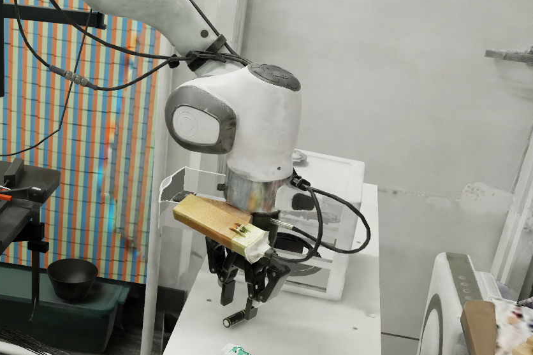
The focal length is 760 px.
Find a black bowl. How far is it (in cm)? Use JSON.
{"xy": [69, 275], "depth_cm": 236.0}
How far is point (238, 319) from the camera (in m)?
1.105
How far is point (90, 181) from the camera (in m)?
2.284
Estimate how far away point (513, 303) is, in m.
1.414
